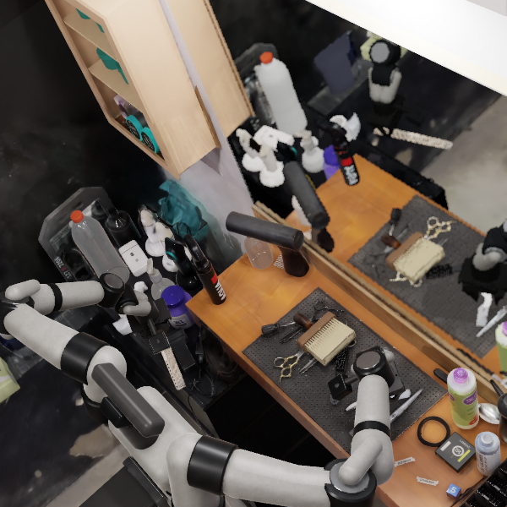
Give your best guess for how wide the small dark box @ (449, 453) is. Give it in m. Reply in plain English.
About 0.06 metres.
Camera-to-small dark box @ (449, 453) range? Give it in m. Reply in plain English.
1.73 metres.
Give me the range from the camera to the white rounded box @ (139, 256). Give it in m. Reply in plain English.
Approximately 2.54 metres.
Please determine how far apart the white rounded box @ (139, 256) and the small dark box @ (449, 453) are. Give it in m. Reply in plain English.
Best guess: 1.13 metres.
